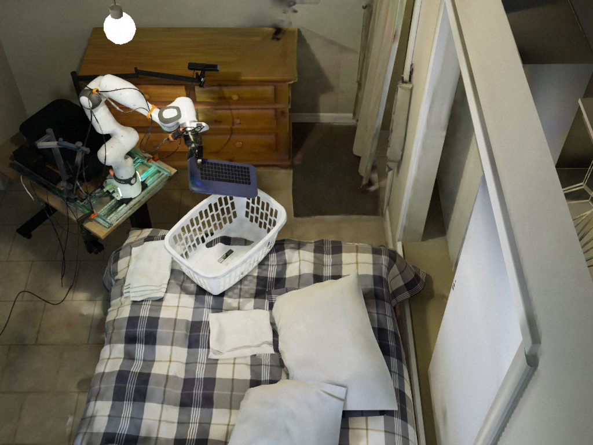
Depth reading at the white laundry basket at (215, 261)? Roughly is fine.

About 3.8 m.

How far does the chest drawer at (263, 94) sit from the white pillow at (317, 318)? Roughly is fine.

About 1.9 m.

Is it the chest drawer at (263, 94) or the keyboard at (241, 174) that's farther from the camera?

The chest drawer.

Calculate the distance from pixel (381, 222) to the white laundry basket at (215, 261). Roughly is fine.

About 1.5 m.

